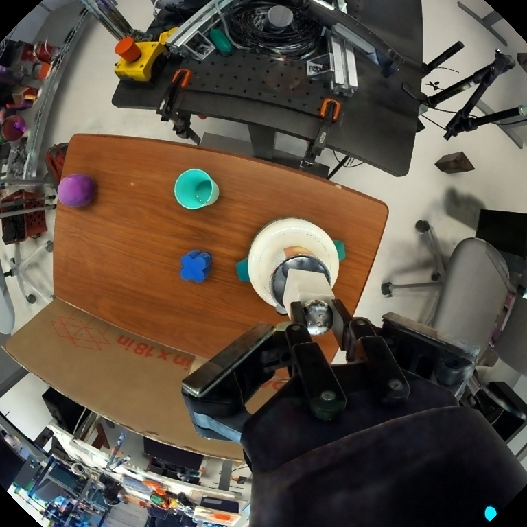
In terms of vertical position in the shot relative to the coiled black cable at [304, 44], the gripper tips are further down.
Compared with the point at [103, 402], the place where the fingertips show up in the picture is higher.
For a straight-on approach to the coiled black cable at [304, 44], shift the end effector 0.9 inches to the right and 14.5 inches up.
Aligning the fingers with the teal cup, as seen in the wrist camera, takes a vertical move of 3.7 inches up.
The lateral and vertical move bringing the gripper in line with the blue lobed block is 5.3 inches to the left and 0.2 inches up.
